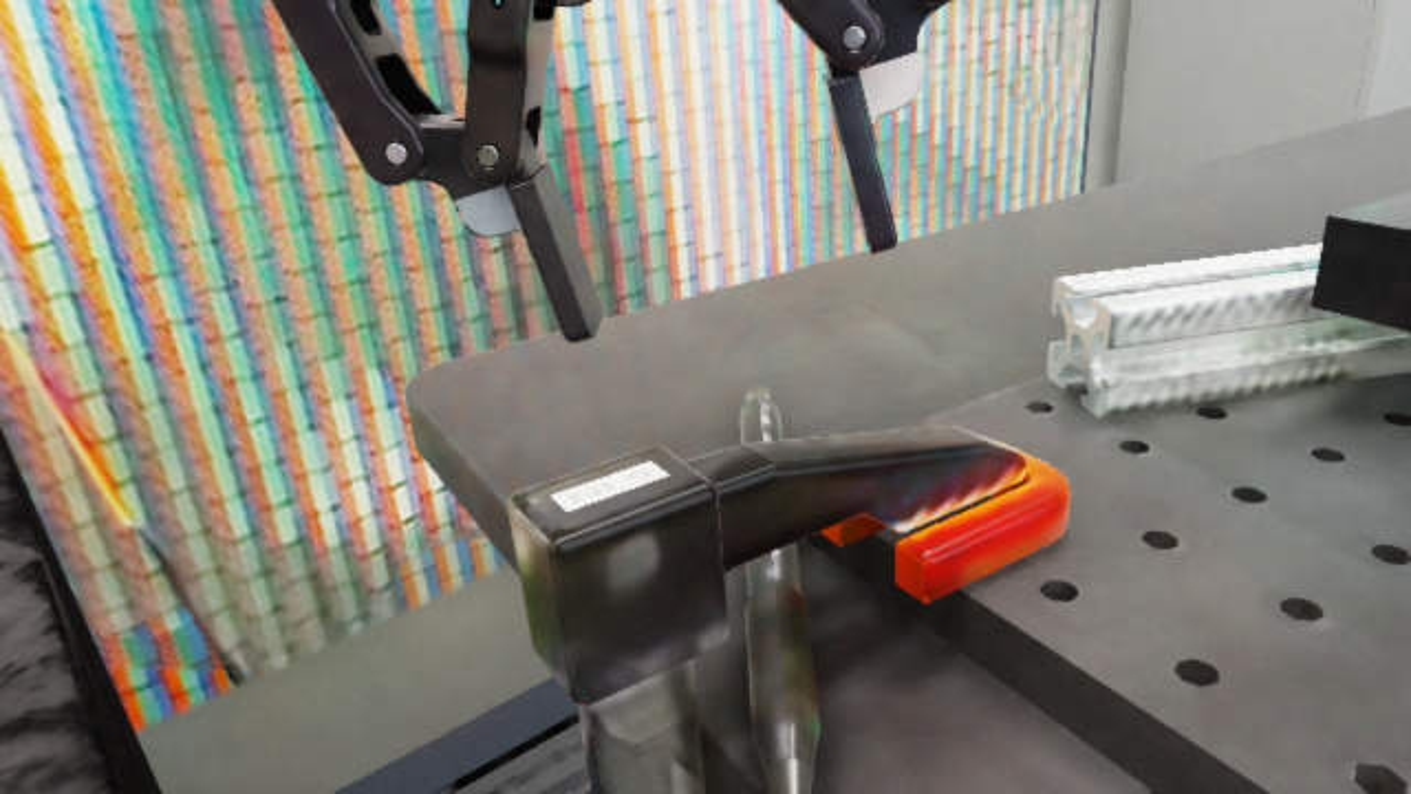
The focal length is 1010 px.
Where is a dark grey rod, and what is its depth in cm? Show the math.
Location: (781, 662)
Edges: (749, 673), (813, 666)
Apparent span = √((813 - 749)² + (673 - 666)²) = 64 px
Real span ≈ 1.0 cm
Depth = focal length × real span / apparent span = 1010 × 1.0 / 64 = 15.8 cm
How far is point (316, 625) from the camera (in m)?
1.087
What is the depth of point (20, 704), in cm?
21.6
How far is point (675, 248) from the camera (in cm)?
125.5
